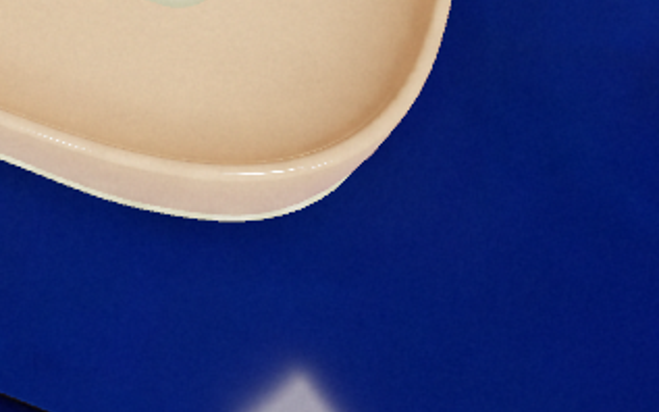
How far apart, point to point, are the spot at pixel [121, 406] and the spot at pixel [3, 32] (millimeters)? Number only. -> 76
So how far away from us is the spot at pixel [94, 259] in this picture (millimeters)? Number only. -> 93
What's the spatial distance between the spot at pixel [622, 344] and the spot at pixel [94, 259] (millimeters)? Number only. -> 106
If I'm looking through this camera, how far away is the spot at pixel [429, 302] (millimeters)? Number only. -> 117
